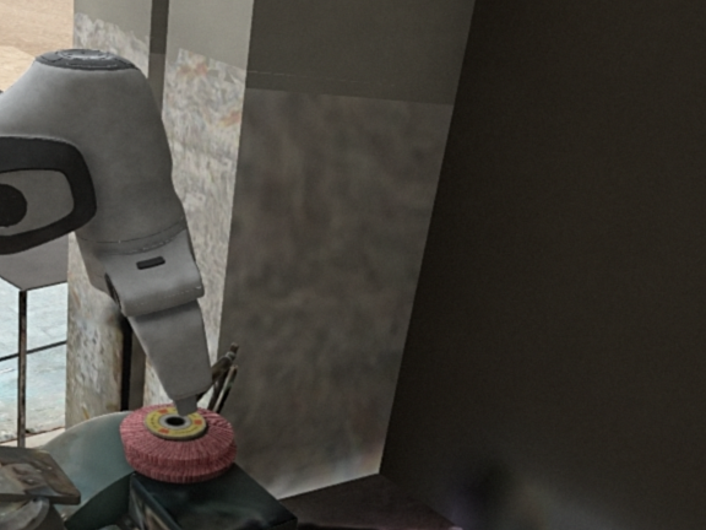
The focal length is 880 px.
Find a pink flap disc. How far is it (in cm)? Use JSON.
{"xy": [216, 444], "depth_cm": 81.9}
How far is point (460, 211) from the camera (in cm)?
111.2
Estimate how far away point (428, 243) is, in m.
1.157
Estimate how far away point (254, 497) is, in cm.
79.5
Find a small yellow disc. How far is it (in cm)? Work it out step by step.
Position in the image: (151, 421)
Opposite edges: (144, 423), (205, 423)
Apparent size = 205 - 144 = 61 px
Actual size ≈ 5.5 cm
Depth = focal length * actual size / apparent size = 880 * 5.5 / 61 = 79.3 cm
